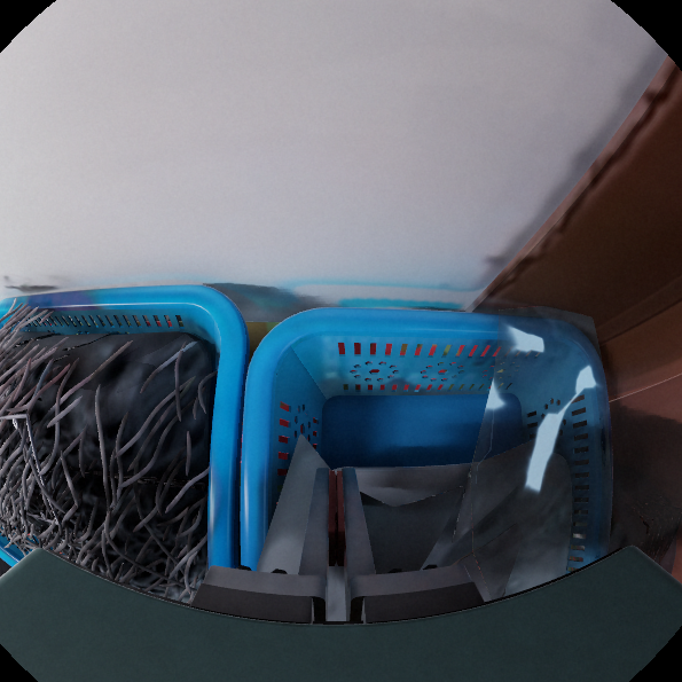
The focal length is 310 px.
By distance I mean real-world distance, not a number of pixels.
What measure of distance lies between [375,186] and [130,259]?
0.143 m

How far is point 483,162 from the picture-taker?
94mm

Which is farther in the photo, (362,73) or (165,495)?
(165,495)

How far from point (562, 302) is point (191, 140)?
19.2 cm

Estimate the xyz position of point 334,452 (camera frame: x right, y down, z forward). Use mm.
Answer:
(-4, 70, 184)

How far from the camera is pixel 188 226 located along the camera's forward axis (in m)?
0.128

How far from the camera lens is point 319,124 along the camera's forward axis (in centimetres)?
8.4

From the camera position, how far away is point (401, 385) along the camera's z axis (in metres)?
0.188

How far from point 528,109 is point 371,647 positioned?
0.467 ft

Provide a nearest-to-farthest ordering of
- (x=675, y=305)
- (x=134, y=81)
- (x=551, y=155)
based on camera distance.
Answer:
(x=134, y=81) < (x=551, y=155) < (x=675, y=305)

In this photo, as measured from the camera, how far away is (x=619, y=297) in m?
0.123

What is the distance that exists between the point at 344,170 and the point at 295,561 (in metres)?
0.160

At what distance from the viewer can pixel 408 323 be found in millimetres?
149

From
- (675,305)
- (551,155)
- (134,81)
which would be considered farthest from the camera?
(675,305)

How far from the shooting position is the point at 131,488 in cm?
11.1

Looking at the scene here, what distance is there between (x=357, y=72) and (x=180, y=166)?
7.4cm

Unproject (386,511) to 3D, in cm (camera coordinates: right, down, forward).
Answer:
(2.1, 7.6, 12.1)

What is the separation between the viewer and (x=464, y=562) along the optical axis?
0.131 metres

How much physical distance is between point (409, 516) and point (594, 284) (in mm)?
148

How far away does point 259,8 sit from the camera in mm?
44

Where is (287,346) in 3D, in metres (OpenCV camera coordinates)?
(-0.025, 0.003, 0.144)

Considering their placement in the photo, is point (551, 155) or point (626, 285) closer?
point (551, 155)

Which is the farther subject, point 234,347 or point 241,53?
point 234,347
